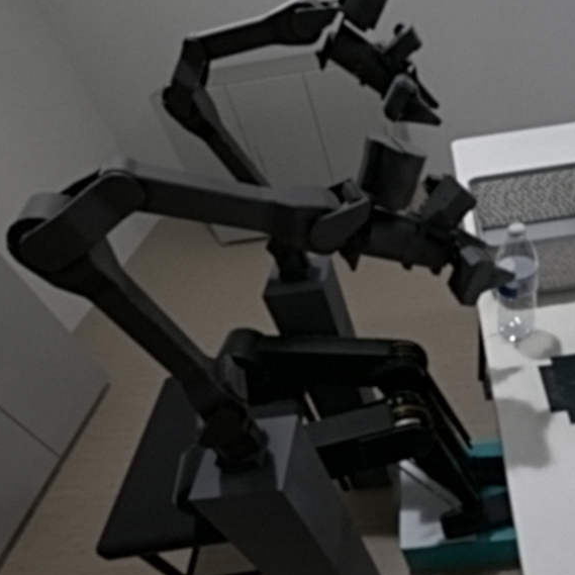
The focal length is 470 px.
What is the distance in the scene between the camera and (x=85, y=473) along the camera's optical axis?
2027 millimetres

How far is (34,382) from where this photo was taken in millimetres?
2089

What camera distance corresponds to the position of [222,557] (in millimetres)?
1481

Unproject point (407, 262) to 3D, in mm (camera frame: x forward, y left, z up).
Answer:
(572, -152, 28)

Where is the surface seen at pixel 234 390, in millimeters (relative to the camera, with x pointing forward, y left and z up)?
(634, 57, -140)

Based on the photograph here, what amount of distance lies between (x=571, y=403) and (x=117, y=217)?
601 mm

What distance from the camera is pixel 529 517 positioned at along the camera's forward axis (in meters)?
0.48

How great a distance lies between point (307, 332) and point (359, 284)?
56.66 inches

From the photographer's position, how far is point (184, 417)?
48.97 inches

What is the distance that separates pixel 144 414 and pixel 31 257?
5.989 ft

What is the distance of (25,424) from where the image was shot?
200.0cm

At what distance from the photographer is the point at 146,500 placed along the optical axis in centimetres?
106.6

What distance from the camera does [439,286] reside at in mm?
2298
